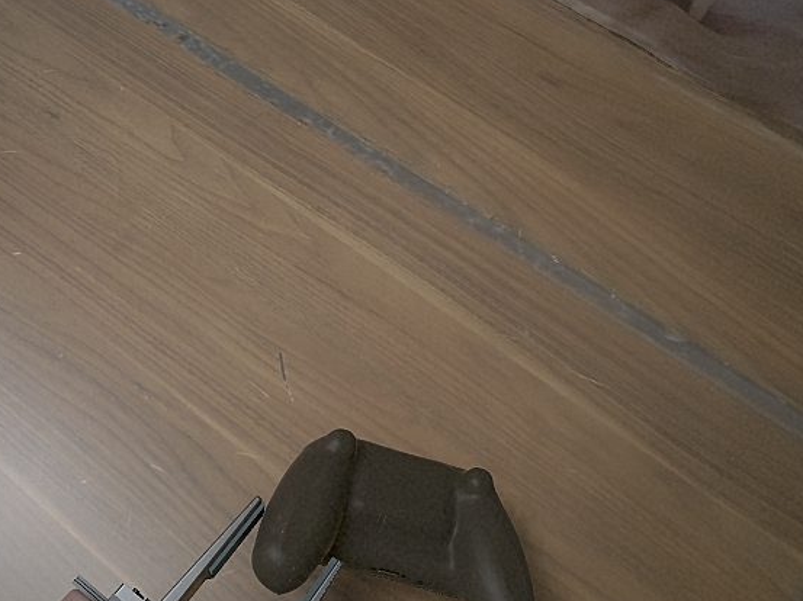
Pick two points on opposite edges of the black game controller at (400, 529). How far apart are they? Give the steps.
Physical size ≈ 14.8 cm
Edge pixels: (268, 503), (525, 555)
Size in pixels = sqrt((525 - 268)^2 + (555 - 503)^2) = 262 px
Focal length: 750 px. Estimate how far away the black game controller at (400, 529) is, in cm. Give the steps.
Depth = focal length * physical size / size in pixels = 750 * 14.8 / 262 = 42.4 cm
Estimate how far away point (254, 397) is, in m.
0.527
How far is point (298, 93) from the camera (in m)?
0.658
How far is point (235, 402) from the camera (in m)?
0.524
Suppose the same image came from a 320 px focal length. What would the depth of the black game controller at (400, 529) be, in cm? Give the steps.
Depth = focal length * physical size / size in pixels = 320 * 14.8 / 262 = 18.1 cm
